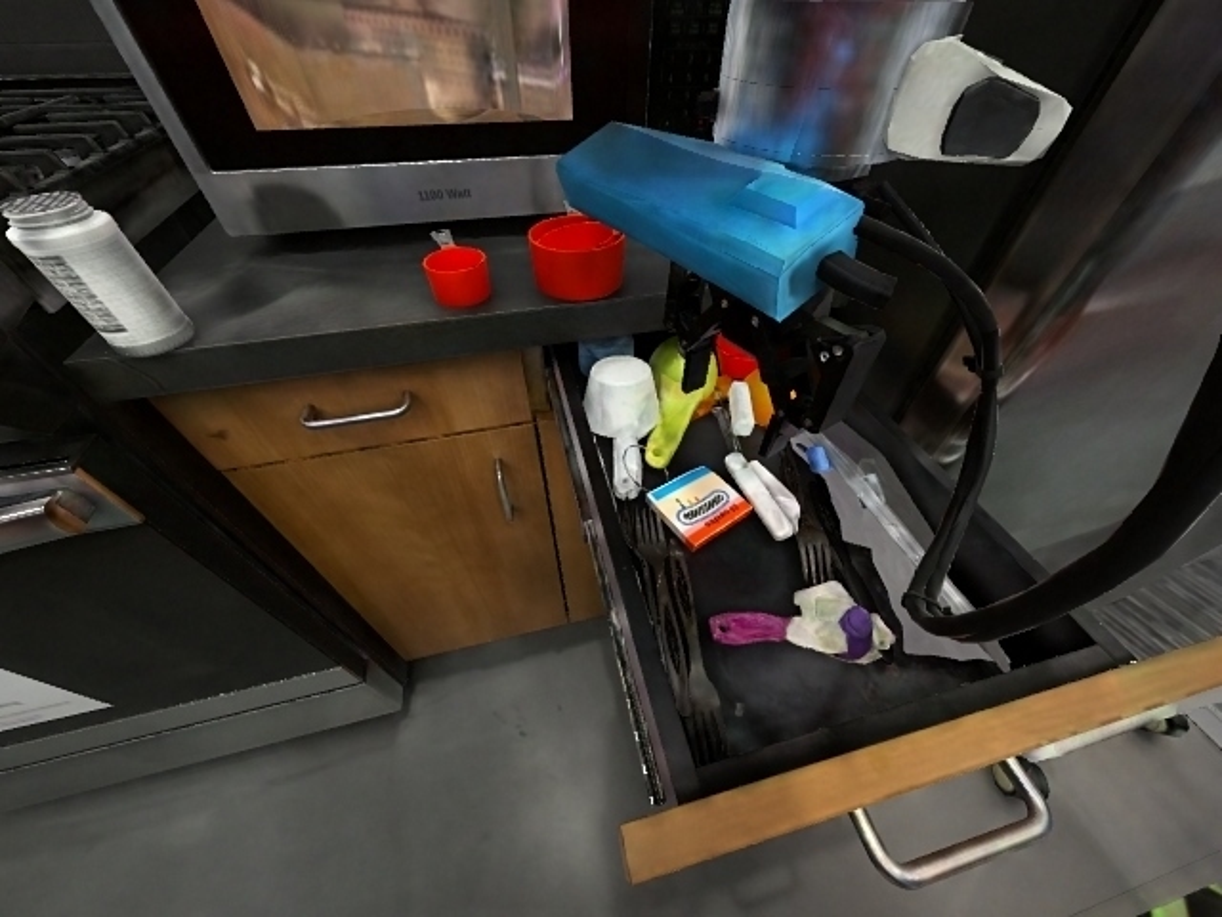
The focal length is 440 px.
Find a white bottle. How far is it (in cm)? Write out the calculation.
Pixel: (128, 291)
Edge pixels: (67, 299), (128, 240)
Size in pixels = √((128 − 67)² + (299 − 240)²) = 85 px
Real size ≈ 5.6 cm
Distance from the camera = focal length × real size / size in pixels = 440 × 5.6 / 85 = 29.0 cm
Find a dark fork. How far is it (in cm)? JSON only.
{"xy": [699, 686], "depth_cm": 30.3}
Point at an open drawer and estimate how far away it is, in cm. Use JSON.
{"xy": [892, 725], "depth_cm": 23.1}
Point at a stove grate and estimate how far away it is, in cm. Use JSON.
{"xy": [21, 102], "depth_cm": 53.3}
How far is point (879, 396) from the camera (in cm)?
45.5
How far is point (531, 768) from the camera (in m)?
0.86
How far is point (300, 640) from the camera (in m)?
0.61
